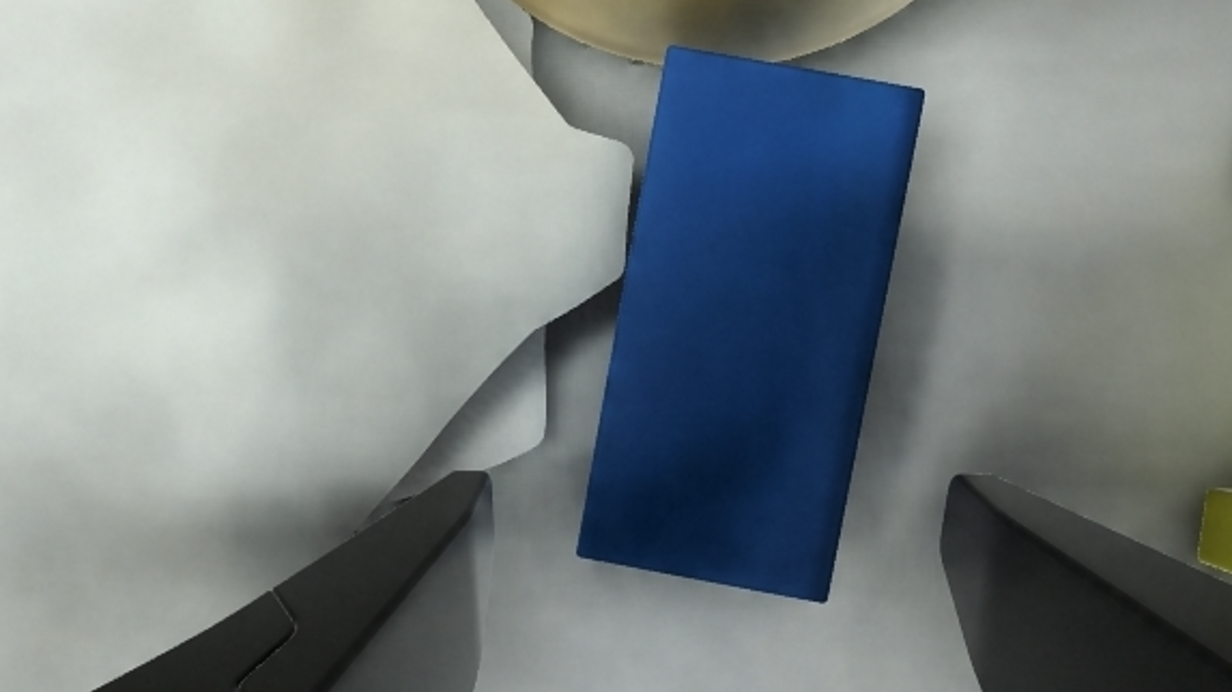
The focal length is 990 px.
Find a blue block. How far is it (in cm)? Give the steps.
Location: (717, 458)
Edges: (700, 580), (797, 66)
Span in pixels = √((797 − 700)² + (580 − 66)²) = 523 px
True span ≈ 6.0 cm
Distance = focal length × true span / span in pixels = 990 × 6.0 / 523 = 11.4 cm
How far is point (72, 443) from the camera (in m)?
0.118
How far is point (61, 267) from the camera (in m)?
0.113
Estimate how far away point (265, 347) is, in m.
0.118
